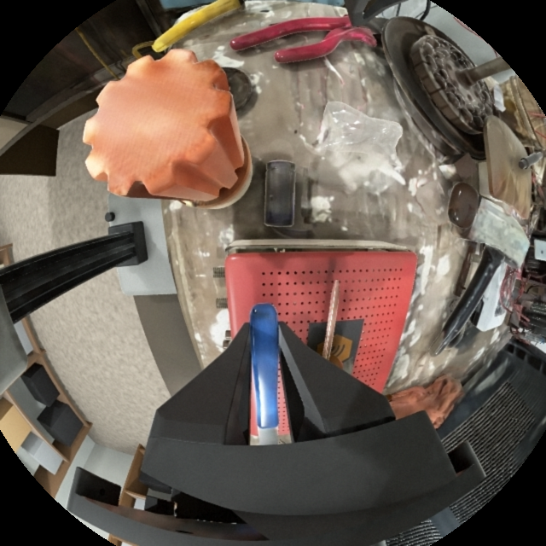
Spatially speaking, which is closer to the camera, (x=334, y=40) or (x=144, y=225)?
(x=334, y=40)

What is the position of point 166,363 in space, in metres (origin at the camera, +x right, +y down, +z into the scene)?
(-0.643, 0.550, 1.125)

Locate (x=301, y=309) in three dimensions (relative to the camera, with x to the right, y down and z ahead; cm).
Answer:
(2.0, 2.5, 14.8)

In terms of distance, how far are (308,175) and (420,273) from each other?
159 mm

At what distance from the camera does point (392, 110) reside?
15.0 cm

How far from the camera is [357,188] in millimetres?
172

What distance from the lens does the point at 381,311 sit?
0.507 ft

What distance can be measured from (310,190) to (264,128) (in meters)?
0.066

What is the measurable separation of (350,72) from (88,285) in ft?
4.743

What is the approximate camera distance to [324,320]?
152mm

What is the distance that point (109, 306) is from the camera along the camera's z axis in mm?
998

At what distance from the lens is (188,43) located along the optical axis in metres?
0.115

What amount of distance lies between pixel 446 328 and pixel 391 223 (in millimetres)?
154

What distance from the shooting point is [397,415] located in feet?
0.812

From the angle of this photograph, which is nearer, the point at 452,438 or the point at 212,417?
the point at 212,417

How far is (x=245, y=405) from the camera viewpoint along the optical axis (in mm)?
86

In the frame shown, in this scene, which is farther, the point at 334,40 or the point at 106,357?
the point at 106,357
